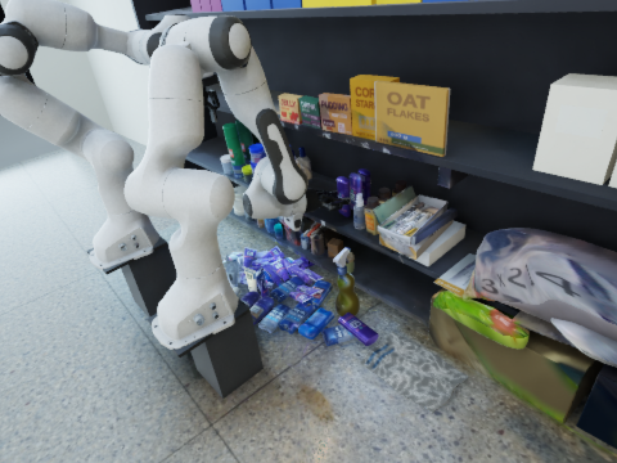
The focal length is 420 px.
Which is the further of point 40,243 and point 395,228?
point 40,243

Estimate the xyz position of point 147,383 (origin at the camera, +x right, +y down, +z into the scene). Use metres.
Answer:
(-0.469, 0.442, 1.214)

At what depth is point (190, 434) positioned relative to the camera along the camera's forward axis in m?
1.064

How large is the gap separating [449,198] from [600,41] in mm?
536

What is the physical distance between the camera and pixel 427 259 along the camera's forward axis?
3.751 ft

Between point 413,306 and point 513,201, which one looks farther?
point 413,306

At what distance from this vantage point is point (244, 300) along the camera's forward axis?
142.5 centimetres

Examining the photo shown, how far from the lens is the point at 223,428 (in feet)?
3.503

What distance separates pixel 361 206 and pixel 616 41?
0.692 m

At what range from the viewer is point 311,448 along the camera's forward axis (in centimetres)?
100.3

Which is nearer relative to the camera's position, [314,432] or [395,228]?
[314,432]

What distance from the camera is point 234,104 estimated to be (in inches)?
40.09

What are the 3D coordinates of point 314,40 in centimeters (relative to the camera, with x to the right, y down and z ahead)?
(1.8, -63.4, 140.7)

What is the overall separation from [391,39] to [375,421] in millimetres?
1018

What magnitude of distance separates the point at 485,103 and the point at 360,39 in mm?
428

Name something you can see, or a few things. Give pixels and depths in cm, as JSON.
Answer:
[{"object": "corn starch box", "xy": [360, 112], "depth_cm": 109.7}, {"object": "blue packet", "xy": [298, 314], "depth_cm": 135.9}, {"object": "green cylindrical container", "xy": [233, 135], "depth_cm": 162.4}, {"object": "grey patterned cloth", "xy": [417, 380], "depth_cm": 113.0}, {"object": "food bag", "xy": [507, 331], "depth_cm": 96.1}]

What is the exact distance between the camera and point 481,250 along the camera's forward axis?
104.4cm

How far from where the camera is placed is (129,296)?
1576 millimetres
